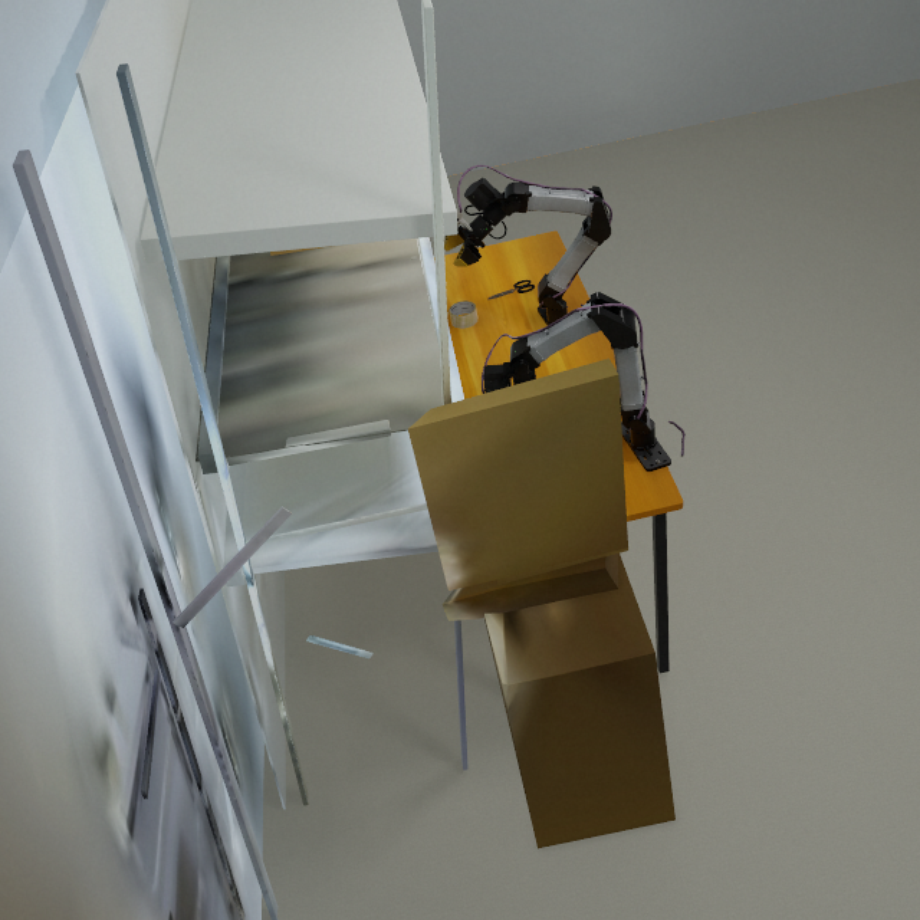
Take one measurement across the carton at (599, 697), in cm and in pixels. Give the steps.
Physical size ≈ 34.4 cm
Opposite edges: (507, 719), (659, 684)
Size in the image = √((659 - 507)² + (719 - 684)²) = 156 px
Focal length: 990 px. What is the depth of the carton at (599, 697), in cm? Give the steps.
Depth = focal length · physical size / size in the image = 990 · 34.4 / 156 = 218.3 cm
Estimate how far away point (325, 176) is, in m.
1.82
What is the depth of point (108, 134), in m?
1.56
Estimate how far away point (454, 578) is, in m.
2.16
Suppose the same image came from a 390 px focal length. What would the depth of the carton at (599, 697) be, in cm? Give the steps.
Depth = focal length · physical size / size in the image = 390 · 34.4 / 156 = 86.0 cm
